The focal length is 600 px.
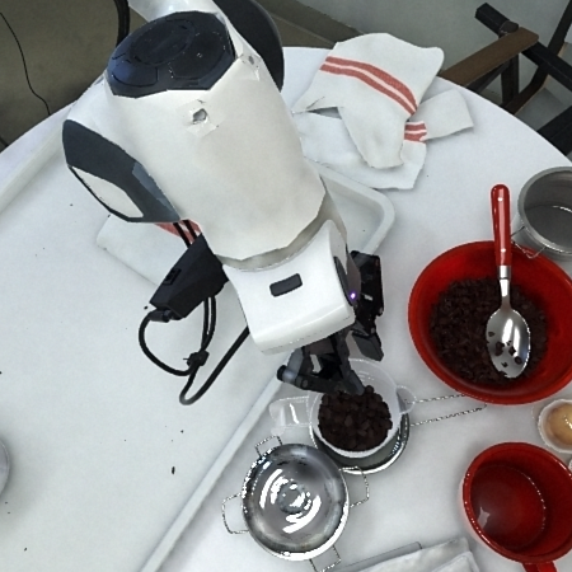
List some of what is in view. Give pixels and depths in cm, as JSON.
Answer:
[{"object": "white cloth", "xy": [357, 73], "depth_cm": 75.9}, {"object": "red mug", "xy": [520, 498], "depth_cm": 56.5}, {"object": "pot lid", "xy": [300, 476], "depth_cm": 54.4}, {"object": "red bowl", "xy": [562, 291], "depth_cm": 59.3}, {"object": "clear plastic cup", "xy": [301, 408], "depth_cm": 54.3}]

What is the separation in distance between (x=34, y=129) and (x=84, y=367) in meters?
0.367

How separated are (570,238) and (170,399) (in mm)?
463

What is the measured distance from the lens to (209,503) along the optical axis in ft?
1.948

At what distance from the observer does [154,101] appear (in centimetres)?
29.3

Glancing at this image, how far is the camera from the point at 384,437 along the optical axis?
576mm

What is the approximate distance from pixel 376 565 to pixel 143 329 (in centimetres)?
29.6

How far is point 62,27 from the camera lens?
6.220ft

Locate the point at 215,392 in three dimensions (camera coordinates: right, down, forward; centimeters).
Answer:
(-7.5, 11.2, 63.1)

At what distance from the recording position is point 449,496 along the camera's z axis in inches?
22.66

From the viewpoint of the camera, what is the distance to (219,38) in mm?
299

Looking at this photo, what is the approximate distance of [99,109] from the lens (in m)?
0.348

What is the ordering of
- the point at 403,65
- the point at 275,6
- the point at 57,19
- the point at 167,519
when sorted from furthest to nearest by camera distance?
the point at 57,19 > the point at 275,6 > the point at 403,65 > the point at 167,519

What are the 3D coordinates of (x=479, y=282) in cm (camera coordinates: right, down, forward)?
(20.1, -0.4, 63.5)

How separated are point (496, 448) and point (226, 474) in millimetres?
257

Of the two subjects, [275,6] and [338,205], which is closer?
[338,205]

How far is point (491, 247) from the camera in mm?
611

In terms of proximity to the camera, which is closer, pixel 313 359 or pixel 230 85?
pixel 230 85
